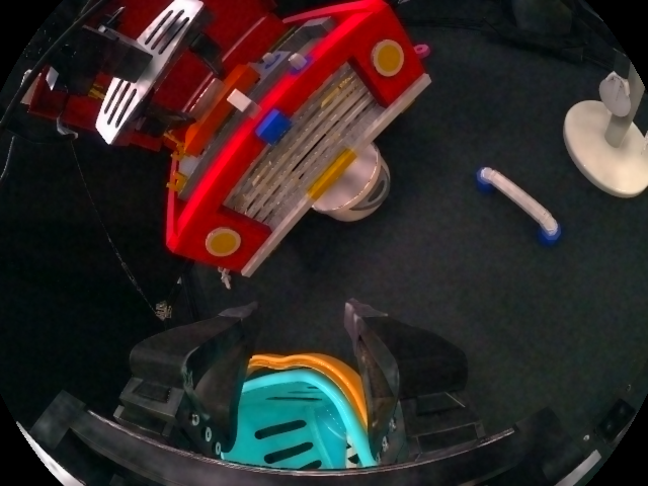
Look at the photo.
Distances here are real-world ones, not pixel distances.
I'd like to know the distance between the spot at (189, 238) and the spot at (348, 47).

23cm

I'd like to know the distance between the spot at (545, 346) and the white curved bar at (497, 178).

17cm

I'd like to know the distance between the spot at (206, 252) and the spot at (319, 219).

18cm

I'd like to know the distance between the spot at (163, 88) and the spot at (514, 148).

49cm

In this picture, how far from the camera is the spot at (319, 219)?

37cm

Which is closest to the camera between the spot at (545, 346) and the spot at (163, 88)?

The spot at (545, 346)

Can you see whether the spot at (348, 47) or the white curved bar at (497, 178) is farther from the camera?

The white curved bar at (497, 178)

